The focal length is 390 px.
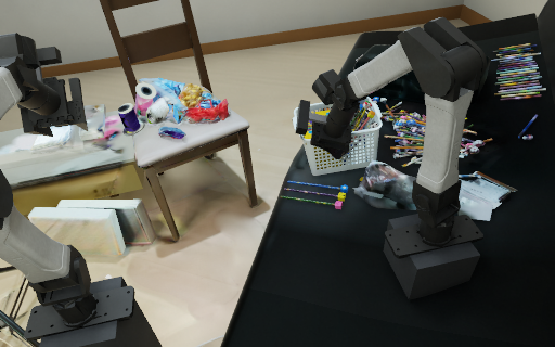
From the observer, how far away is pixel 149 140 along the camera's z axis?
143.3cm

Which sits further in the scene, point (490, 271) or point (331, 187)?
point (331, 187)

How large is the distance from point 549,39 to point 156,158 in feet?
4.948

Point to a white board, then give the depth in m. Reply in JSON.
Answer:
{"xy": [143, 228], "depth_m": 1.591}

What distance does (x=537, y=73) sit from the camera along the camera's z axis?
136.9cm

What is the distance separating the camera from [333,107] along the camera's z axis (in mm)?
919

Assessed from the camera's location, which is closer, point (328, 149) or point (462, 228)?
point (462, 228)

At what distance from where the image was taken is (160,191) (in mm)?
1482

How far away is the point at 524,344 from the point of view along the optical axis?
735 mm

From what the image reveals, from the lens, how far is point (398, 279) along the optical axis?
91.0cm

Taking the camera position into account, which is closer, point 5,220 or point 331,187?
point 5,220

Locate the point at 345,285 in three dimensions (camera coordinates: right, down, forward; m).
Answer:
(0.163, 0.270, 0.943)

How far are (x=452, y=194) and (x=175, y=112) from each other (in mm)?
1050

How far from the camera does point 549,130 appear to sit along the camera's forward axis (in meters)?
1.145

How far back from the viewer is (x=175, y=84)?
156.9 cm

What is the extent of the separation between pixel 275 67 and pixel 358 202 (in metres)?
1.910

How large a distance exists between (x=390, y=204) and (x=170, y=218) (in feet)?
2.936

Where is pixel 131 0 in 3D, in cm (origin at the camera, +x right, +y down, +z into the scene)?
(-55.1, -65.3, 147.9)
